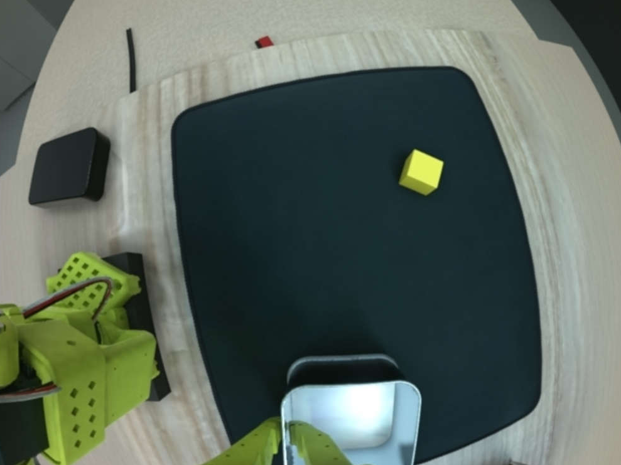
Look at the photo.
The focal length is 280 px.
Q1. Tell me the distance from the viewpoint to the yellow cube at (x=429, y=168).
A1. About 15.2cm.

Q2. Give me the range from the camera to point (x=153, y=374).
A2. About 14.2cm.

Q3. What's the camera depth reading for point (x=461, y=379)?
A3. About 15.2cm.

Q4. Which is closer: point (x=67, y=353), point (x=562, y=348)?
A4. Point (x=67, y=353).

